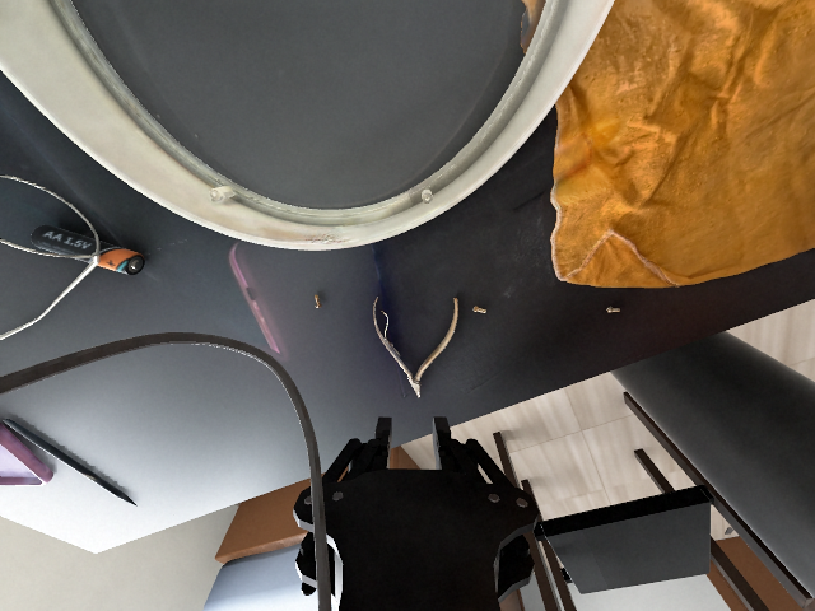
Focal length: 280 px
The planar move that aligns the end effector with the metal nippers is 1.3 cm to the right and 3.4 cm up.
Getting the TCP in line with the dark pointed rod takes 32.7 cm to the left and 8.9 cm down.
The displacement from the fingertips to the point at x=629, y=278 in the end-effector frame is 13.6 cm to the right, 9.4 cm up and 1.0 cm forward.
